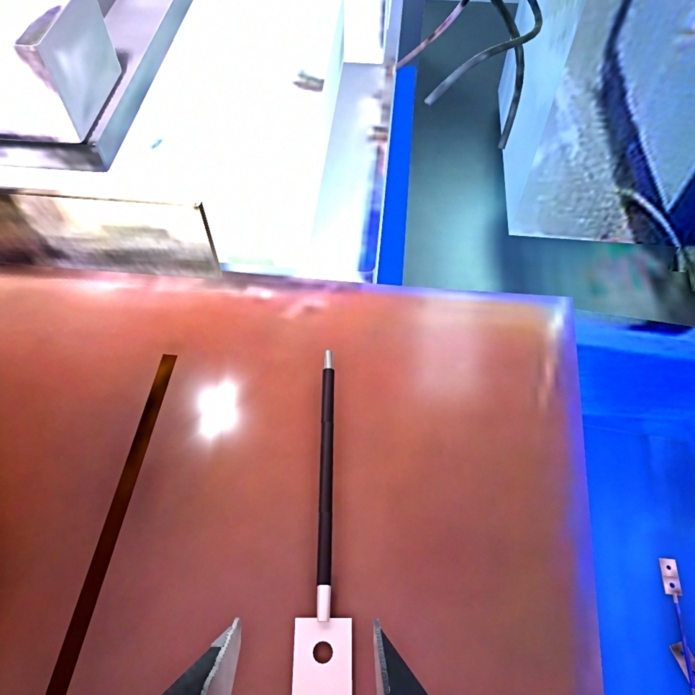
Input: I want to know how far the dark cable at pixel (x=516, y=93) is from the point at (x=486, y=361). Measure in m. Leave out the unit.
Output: 0.141
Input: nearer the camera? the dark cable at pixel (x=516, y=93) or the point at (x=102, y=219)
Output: point at (x=102, y=219)
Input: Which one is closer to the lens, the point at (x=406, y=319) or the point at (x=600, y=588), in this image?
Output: point at (x=406, y=319)
